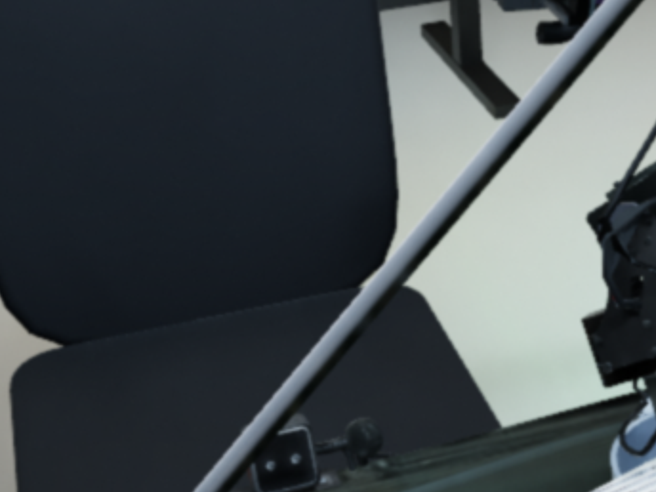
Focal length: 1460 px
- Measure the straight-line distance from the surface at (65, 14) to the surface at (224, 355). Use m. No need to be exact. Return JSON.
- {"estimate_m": 0.4}
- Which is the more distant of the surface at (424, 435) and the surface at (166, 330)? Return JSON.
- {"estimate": "surface at (166, 330)"}
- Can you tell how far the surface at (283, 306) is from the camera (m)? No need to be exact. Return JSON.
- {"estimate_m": 1.5}
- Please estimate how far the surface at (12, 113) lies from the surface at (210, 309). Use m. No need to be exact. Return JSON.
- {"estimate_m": 0.3}
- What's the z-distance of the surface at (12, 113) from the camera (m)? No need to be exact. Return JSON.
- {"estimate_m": 1.4}
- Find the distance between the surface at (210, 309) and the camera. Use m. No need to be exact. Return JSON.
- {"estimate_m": 1.5}
